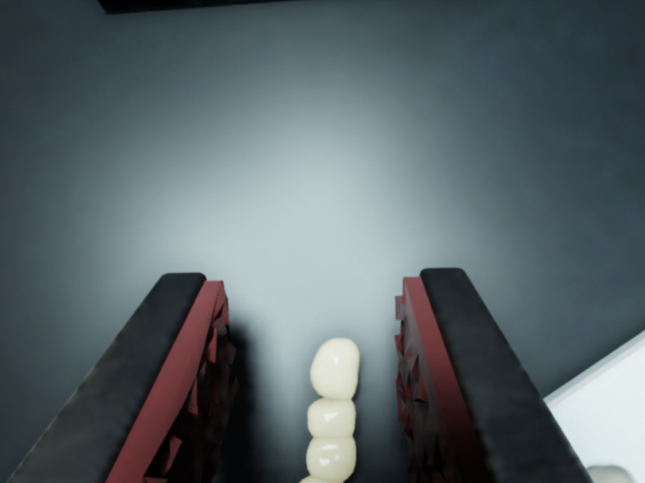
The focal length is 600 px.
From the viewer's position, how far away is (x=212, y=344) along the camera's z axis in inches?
2.44

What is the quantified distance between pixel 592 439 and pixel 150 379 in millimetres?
63

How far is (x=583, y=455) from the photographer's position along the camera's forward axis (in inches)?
3.23

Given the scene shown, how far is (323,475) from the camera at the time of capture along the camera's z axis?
8.5cm

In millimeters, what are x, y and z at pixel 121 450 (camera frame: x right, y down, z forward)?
(-14, 15, 43)

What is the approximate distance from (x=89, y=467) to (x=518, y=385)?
0.032m

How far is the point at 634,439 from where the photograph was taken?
0.082 meters

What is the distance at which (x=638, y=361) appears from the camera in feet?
0.275

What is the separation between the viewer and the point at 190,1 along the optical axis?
0.338ft

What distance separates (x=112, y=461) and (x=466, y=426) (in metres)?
0.025

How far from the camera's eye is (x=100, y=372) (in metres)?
0.052

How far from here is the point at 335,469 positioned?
85mm

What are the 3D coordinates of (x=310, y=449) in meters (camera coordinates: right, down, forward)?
(-0.002, 0.030, 0.086)

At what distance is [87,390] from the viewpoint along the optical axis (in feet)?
0.162

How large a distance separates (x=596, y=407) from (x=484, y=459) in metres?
0.051

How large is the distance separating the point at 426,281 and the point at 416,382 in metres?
0.013

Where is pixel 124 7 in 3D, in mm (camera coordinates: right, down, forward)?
(-33, -39, 104)
